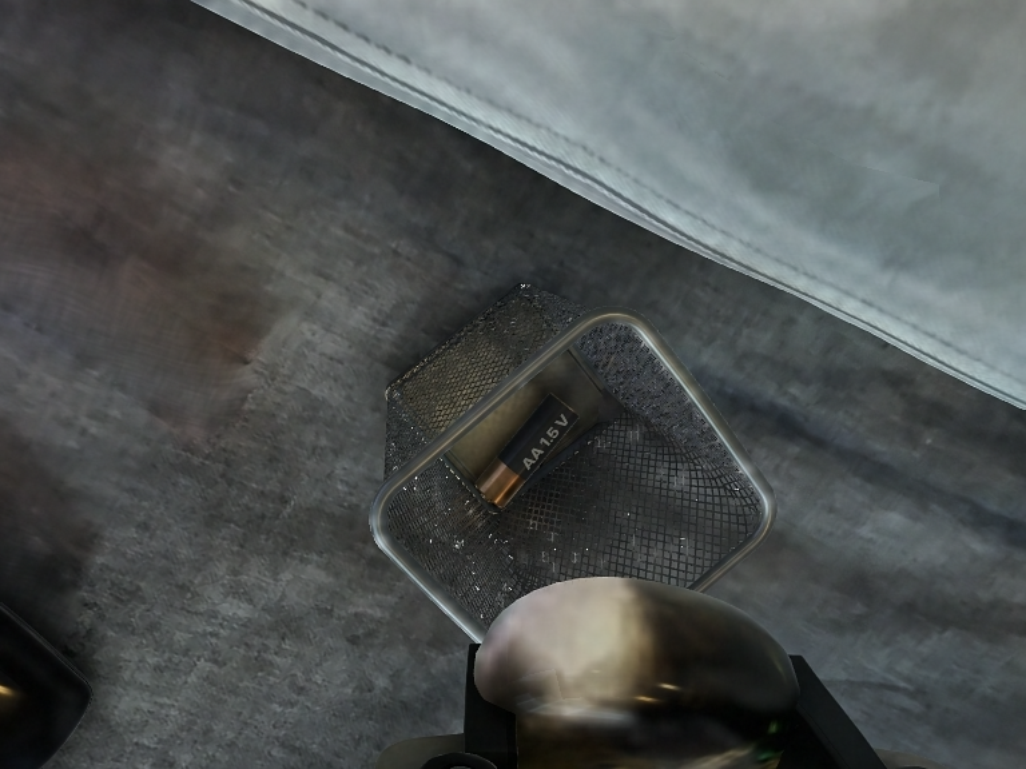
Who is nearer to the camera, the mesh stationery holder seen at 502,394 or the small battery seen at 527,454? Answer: The mesh stationery holder is the nearer one.
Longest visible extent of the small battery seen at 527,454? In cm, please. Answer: Probably 4.9 centimetres.
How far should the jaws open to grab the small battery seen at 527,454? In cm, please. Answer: It's about 1.5 centimetres across.
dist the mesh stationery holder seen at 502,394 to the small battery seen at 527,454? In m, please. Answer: Just about 0.108 metres.
